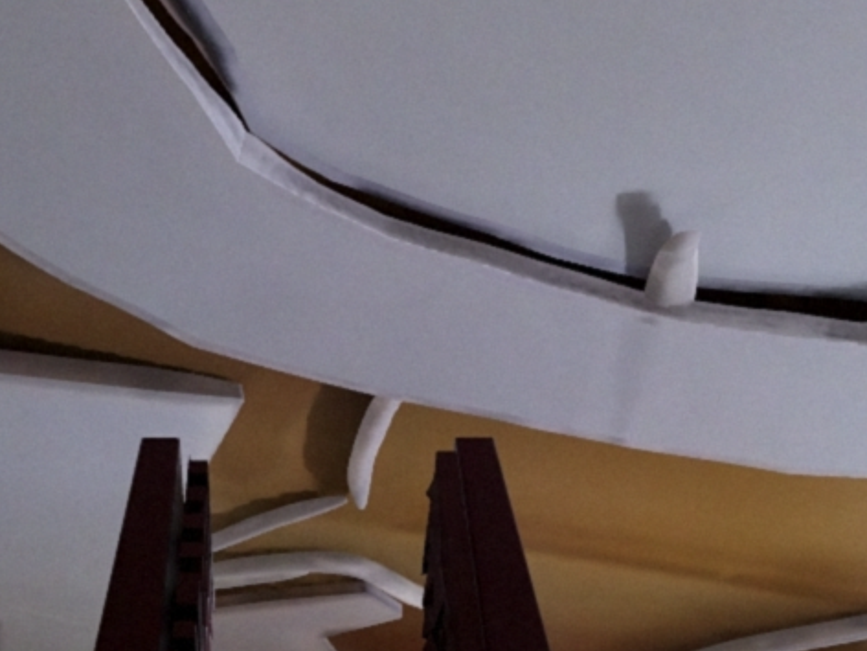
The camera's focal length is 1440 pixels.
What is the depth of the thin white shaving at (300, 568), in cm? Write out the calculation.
Physical span ≈ 3.9 cm
Edge pixels: (234, 559), (420, 585)
Span in pixels = √((420 - 234)² + (585 - 559)²) = 188 px
Distance from the camera = focal length × physical span / span in pixels = 1440 × 3.9 / 188 = 29.9 cm
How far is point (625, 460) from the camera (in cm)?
25.2
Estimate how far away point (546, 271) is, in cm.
19.5
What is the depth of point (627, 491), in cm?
26.1
